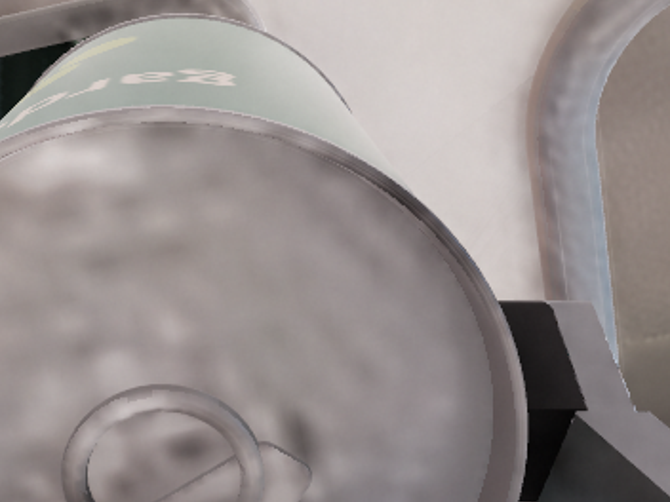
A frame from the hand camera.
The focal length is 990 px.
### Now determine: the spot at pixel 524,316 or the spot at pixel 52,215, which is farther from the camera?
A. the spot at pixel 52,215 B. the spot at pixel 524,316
B

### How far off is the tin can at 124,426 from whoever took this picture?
4 inches

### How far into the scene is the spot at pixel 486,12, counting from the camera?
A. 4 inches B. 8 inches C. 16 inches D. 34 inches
B

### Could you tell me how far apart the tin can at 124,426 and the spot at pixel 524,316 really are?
2 inches

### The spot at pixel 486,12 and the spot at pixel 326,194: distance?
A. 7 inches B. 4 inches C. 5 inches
C

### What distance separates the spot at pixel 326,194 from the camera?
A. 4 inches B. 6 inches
A

